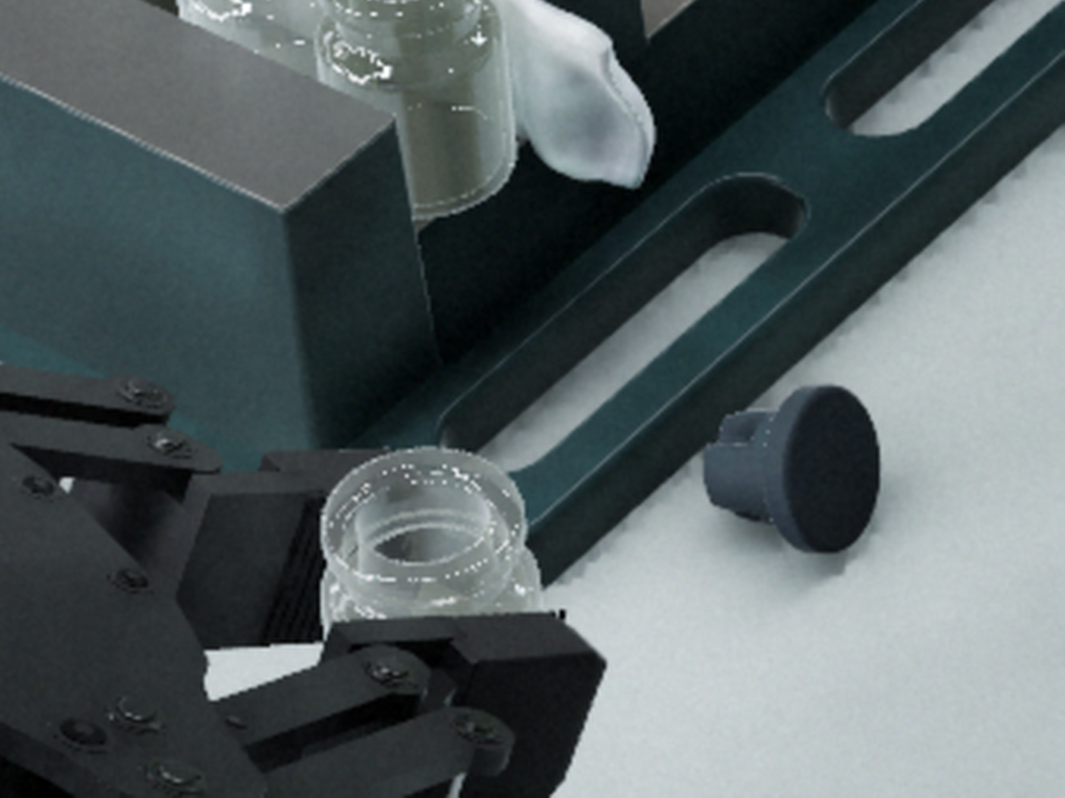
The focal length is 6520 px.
Prompt: I'm curious how wide the dark rubber stopper is.
Response: ~2.0 centimeters.

